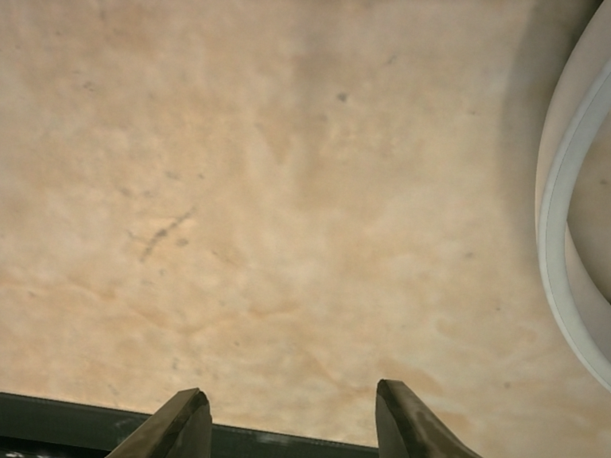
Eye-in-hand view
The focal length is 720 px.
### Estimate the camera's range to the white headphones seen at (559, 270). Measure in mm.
208 millimeters

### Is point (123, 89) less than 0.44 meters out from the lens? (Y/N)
Y

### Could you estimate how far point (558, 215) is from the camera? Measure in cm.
19.6 centimeters

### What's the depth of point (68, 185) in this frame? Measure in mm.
244 millimeters

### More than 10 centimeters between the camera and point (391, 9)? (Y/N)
Y

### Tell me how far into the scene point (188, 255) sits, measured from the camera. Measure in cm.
25.7 centimeters

